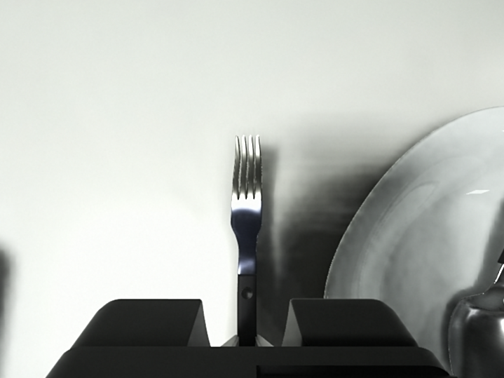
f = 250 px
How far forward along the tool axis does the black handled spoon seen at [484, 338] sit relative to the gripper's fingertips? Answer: 0.9 centimeters
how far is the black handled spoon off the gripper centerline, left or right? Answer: right: 14.9 centimeters
